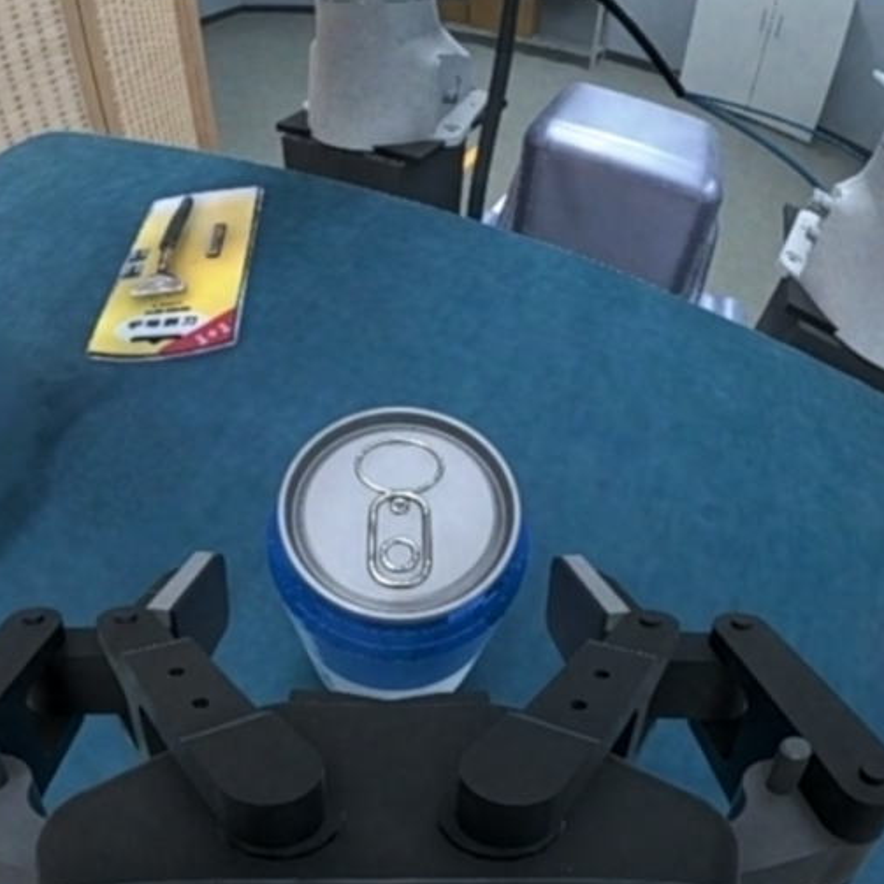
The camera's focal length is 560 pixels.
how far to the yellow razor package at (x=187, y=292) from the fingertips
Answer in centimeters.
27.3
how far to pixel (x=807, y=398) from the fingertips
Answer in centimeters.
32.0
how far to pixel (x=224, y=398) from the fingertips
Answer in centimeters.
18.2
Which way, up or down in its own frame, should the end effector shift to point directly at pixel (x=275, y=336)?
up
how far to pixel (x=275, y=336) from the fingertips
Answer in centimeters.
21.2
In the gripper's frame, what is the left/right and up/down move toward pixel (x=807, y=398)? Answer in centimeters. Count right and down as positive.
[27.6, -3.6]
